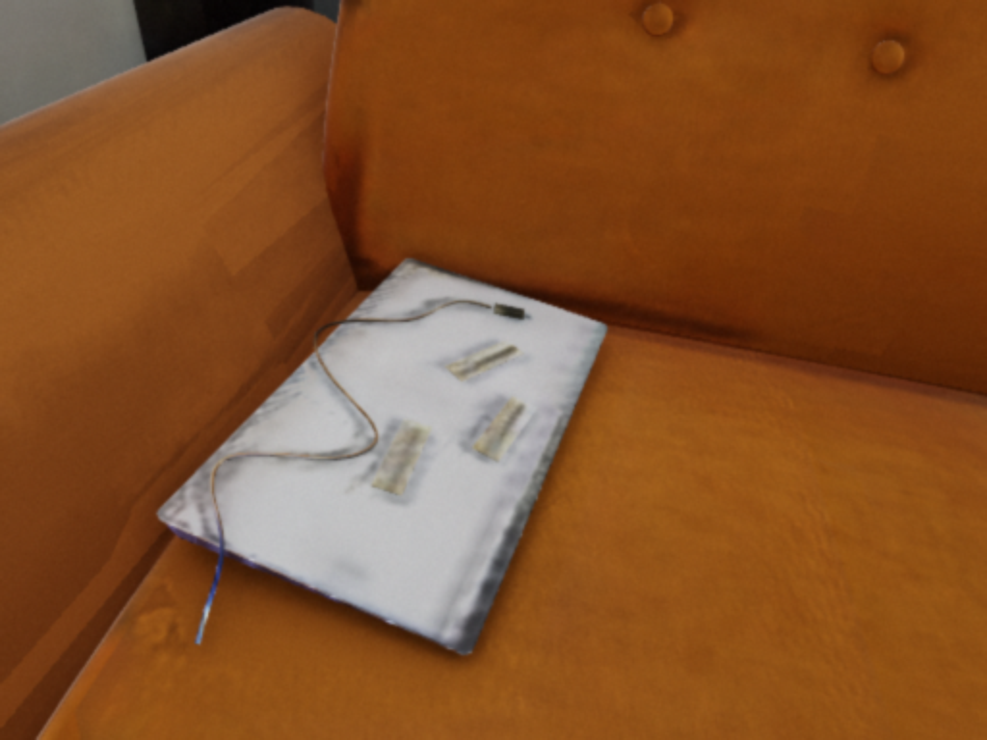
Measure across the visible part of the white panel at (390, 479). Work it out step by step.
Actual size ~ 18.0 cm
Edges: (248, 420), (522, 534)
Size in pixels = sqrt((522 - 248)**2 + (534 - 420)**2) = 297 px
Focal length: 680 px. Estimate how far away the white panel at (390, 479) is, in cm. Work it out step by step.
Distance = focal length * actual size / size in pixels = 680 * 18.0 / 297 = 41.2 cm
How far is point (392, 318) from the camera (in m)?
0.515
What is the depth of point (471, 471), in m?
0.413
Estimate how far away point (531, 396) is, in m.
0.473
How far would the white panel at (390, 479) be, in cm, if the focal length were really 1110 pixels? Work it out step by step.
Distance = focal length * actual size / size in pixels = 1110 * 18.0 / 297 = 67.3 cm
